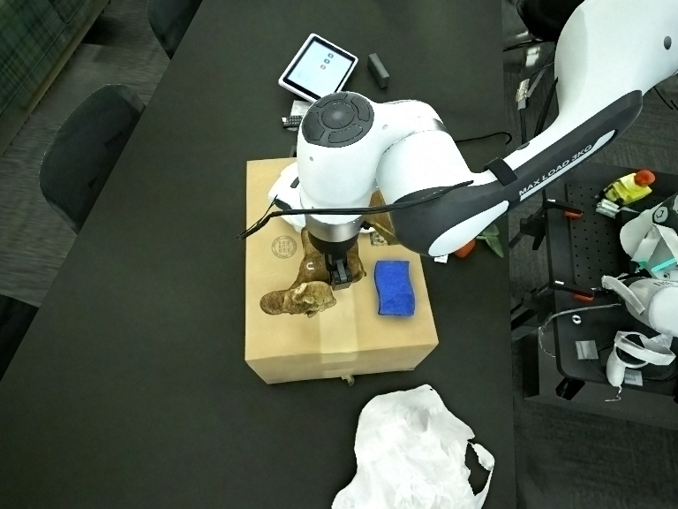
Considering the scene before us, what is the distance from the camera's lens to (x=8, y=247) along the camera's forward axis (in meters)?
1.88

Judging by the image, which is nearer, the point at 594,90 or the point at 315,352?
the point at 594,90

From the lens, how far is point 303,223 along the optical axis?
504 mm

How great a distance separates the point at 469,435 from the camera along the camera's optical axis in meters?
0.88

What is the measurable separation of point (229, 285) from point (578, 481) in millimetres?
1520

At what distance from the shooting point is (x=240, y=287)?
3.432 ft

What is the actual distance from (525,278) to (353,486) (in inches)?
56.57

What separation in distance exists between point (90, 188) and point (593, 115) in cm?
132.6

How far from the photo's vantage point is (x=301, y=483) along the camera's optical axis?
84.8cm

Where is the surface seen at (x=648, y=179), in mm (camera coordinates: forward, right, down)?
(888, 705, -170)

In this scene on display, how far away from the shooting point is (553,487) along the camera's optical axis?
1.49 meters

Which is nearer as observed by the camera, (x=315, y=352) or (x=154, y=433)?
(x=315, y=352)

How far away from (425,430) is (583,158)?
673 mm

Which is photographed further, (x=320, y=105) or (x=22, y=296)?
(x=22, y=296)

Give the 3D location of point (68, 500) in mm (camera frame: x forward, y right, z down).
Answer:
(826, -573, 521)

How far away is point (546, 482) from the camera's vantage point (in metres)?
1.50

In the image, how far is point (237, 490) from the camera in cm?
84.1
